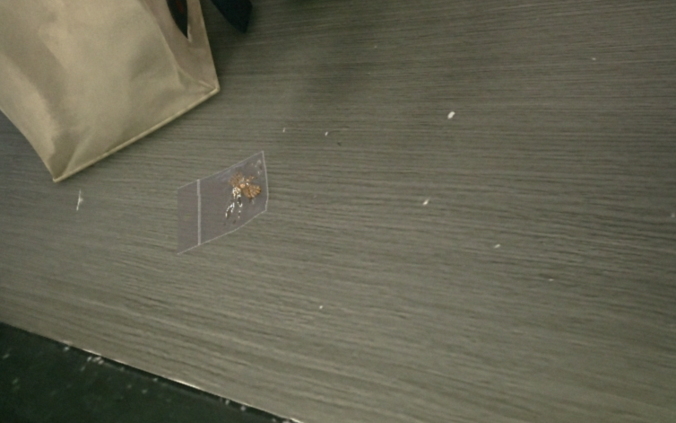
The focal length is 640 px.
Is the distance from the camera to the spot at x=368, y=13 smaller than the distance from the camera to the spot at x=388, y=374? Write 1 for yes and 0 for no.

0

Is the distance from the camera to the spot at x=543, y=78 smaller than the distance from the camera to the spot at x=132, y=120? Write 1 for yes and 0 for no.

1

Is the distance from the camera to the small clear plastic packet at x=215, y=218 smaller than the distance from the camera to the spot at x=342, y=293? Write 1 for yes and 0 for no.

0

